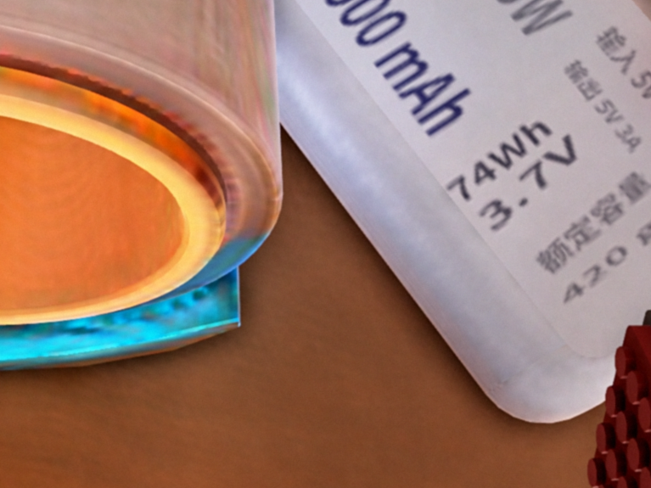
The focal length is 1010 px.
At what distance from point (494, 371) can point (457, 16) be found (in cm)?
6.4

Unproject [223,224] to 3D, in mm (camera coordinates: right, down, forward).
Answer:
(-15, -3, 144)

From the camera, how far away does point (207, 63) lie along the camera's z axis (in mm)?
123

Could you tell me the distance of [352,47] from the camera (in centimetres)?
18.2

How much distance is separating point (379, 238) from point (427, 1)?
44 mm

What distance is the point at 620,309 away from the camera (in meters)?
0.170

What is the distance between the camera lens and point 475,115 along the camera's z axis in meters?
0.179

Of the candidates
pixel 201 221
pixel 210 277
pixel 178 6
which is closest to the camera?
pixel 178 6

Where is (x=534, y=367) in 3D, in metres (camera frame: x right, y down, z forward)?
(0.035, 0.021, 0.169)

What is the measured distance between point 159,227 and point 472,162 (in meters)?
0.056

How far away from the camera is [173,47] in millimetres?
118

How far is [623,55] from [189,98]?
0.096 meters

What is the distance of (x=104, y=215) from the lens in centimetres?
17.1

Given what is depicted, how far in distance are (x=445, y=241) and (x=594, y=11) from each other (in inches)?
2.04

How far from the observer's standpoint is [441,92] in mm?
180

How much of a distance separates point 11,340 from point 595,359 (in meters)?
0.105

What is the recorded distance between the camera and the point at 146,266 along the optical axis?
0.162 meters

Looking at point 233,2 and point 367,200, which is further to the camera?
point 367,200

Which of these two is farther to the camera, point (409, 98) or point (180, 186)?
point (409, 98)

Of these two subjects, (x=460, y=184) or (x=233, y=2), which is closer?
(x=233, y=2)

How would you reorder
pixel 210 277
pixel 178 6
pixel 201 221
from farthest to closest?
pixel 210 277 > pixel 201 221 > pixel 178 6

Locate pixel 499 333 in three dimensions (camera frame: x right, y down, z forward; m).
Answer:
(0.029, 0.015, 0.171)

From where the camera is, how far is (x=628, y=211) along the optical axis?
176mm
